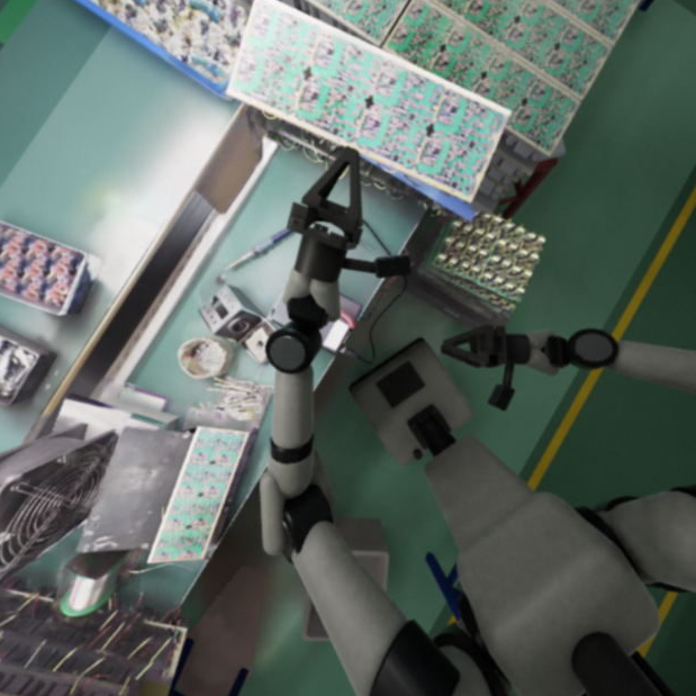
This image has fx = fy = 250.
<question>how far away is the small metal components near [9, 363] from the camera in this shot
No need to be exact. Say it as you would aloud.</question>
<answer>Fifty-four centimetres</answer>
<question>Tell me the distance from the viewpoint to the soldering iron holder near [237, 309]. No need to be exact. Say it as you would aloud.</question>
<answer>Fifty-six centimetres</answer>
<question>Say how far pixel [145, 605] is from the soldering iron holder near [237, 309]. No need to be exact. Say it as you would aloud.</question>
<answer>Seventy-five centimetres</answer>
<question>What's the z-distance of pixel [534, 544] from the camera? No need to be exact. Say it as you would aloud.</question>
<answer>Thirty-four centimetres</answer>
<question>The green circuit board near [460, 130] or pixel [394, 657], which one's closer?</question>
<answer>The green circuit board near [460, 130]</answer>
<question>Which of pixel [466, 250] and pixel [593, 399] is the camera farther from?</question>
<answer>Pixel [593, 399]</answer>
